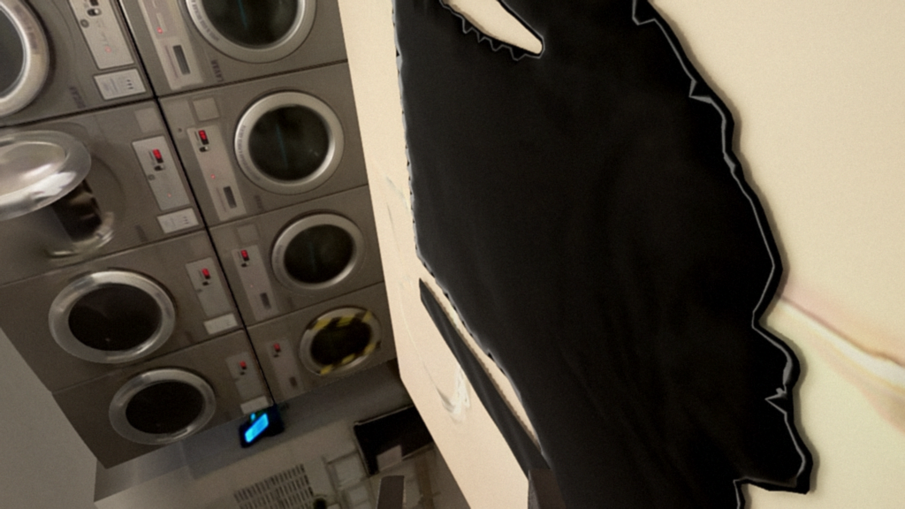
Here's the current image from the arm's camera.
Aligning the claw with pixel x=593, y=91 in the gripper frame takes 3 in to the right and 5 in up.
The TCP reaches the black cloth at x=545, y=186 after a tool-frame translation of 3 in to the right, 2 in up and 10 in forward.
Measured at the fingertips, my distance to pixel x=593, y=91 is 9 in.
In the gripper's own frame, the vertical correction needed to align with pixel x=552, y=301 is 2 in down.
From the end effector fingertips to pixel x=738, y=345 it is 7 in.
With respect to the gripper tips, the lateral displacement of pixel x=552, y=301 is 4 in to the right.
